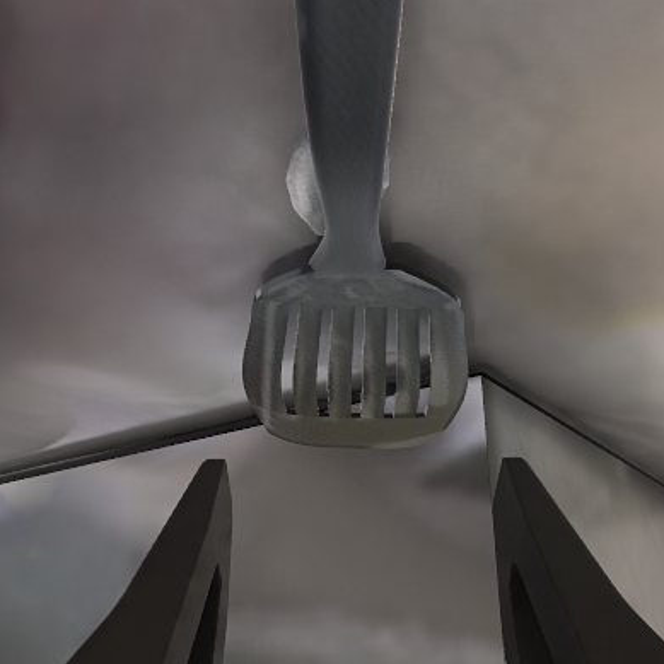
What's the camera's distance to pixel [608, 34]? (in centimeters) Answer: around 18.8 cm
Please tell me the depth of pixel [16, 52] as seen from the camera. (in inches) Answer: around 7.6 in
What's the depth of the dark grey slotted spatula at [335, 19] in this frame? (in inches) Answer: around 5.9 in
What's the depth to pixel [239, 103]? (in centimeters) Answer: around 20.9 cm
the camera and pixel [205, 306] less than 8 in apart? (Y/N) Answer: N
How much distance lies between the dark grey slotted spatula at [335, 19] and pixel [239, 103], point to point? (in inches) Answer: around 2.5 in
